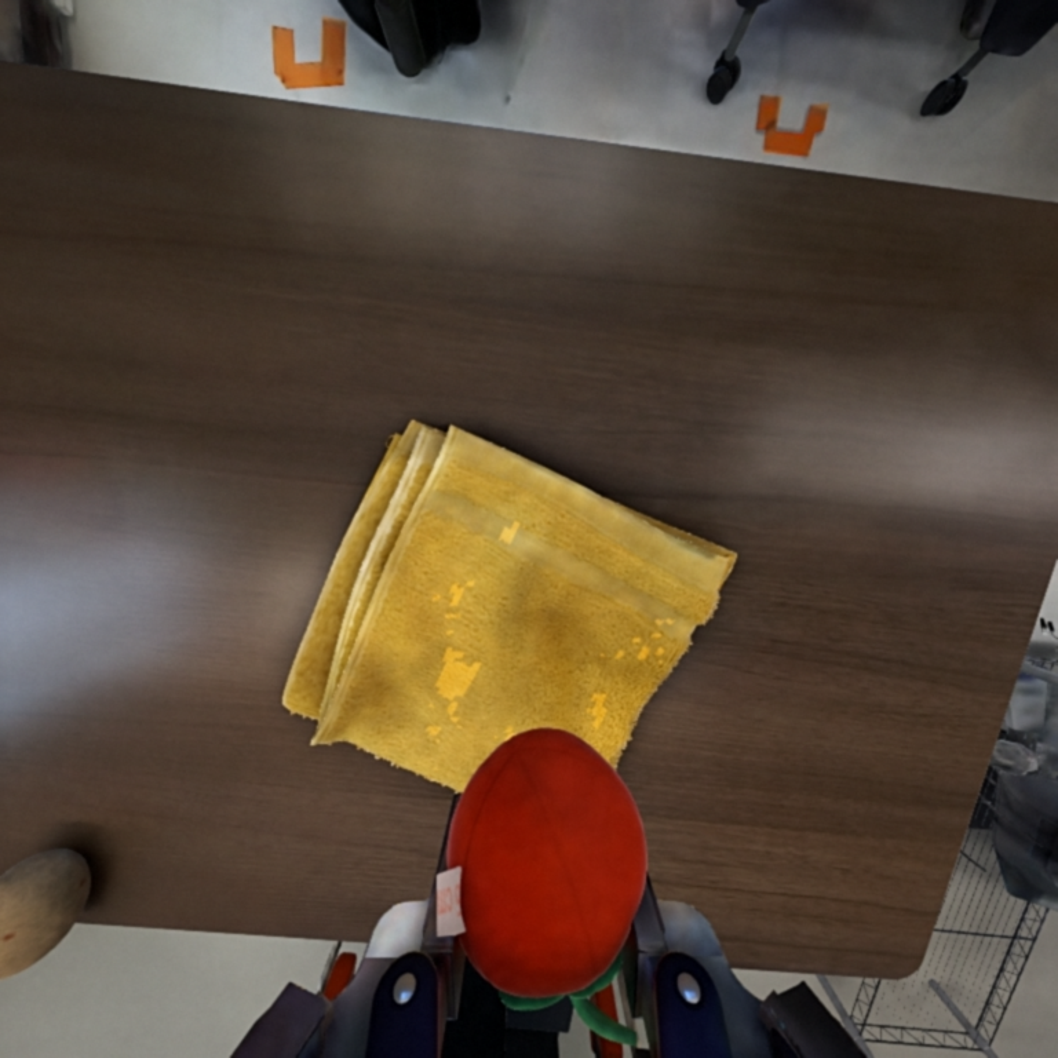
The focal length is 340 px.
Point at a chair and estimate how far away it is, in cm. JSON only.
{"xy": [1006, 32], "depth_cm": 61.6}
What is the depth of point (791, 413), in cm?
16.8
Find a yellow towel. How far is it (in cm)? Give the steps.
Pixel: (548, 572)
Edge pixels: (333, 563), (647, 701)
Size in the image = √((647 - 333)² + (701 - 563)²) = 343 px
True size ≈ 17.3 cm
Distance = focal length × true size / size in the image = 340 × 17.3 / 343 = 17.1 cm
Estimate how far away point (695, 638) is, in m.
0.185
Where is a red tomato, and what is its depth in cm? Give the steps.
Pixel: (559, 809)
Edge pixels: (436, 877), (643, 890)
Size in the image = √((643 - 436)² + (890 - 877)²) = 207 px
True size ≈ 4.7 cm
Distance = focal length × true size / size in the image = 340 × 4.7 / 207 = 7.7 cm
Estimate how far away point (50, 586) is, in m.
0.177
